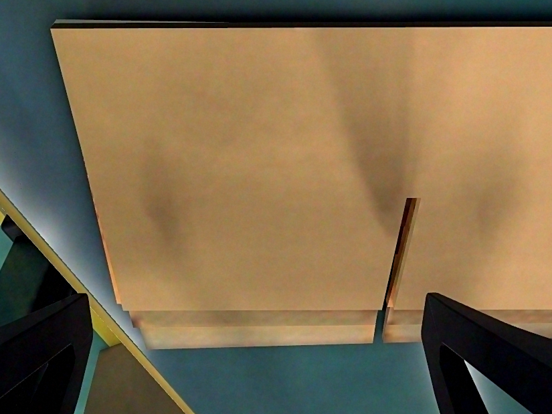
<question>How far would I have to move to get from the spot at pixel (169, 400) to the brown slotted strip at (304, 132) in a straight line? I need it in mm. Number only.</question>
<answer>1369</answer>
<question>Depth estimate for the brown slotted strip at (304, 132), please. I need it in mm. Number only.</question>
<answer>138</answer>
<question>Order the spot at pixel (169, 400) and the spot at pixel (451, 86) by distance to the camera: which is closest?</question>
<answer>spot at pixel (451, 86)</answer>
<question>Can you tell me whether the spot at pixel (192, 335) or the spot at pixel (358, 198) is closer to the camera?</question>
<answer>spot at pixel (358, 198)</answer>
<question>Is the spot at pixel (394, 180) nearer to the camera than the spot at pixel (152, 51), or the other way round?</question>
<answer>spot at pixel (152, 51)</answer>
